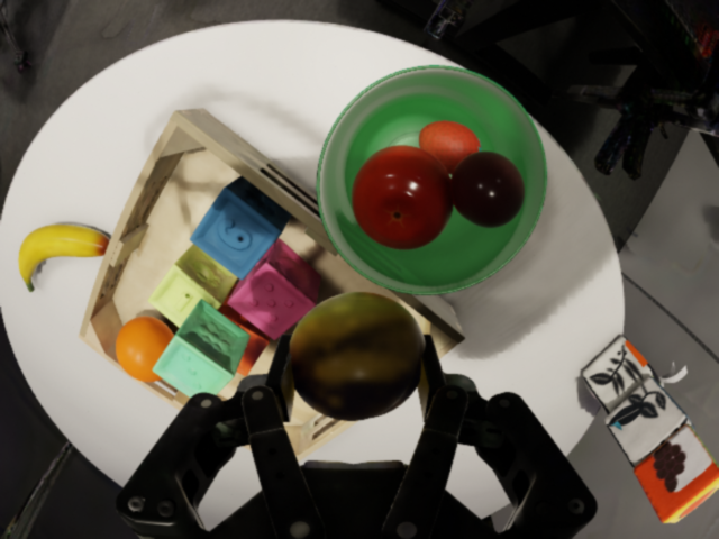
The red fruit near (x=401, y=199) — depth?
about 221 mm

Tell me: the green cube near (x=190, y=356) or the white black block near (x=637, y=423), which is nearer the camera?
the green cube

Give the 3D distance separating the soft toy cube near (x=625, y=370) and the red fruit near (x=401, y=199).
about 364 mm

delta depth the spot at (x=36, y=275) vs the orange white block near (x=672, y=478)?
about 121 mm

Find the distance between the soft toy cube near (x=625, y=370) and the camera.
about 338 mm

